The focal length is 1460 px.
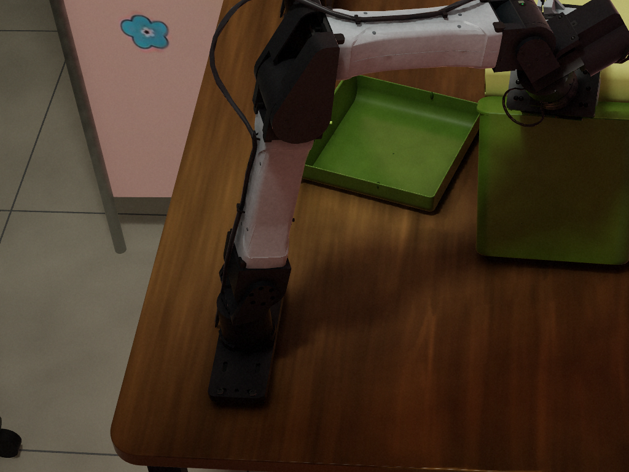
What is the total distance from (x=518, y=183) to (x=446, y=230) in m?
0.148

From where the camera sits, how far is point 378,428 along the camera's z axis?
1.695m

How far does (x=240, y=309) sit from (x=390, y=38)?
0.388 meters

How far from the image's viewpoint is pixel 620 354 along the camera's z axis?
174.1 centimetres

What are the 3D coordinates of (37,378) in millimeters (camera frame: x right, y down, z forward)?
(-521, 268, 2746)

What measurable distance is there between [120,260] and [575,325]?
1.363m

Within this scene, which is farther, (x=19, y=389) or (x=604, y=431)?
(x=19, y=389)

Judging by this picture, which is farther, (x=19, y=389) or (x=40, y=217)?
(x=40, y=217)

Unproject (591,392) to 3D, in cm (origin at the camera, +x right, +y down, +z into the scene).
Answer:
(32.4, 18.3, 170.5)

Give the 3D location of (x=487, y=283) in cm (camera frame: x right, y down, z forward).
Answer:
(21.8, 6.0, 183.5)

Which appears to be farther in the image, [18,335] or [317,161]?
[18,335]

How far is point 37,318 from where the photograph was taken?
285.0 cm

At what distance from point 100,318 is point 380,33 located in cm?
148.6

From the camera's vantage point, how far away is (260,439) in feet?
5.567

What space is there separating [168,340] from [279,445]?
0.717ft

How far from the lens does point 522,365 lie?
5.712ft

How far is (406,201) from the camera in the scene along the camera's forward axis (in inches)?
75.59

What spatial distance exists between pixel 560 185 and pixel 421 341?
256 millimetres

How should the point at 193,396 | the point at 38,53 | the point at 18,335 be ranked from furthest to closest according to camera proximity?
the point at 38,53
the point at 18,335
the point at 193,396

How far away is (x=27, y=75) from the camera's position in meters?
3.373

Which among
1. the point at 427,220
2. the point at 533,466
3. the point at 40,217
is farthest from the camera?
the point at 40,217

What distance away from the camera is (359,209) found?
6.378 ft

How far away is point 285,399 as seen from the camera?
1.734 metres
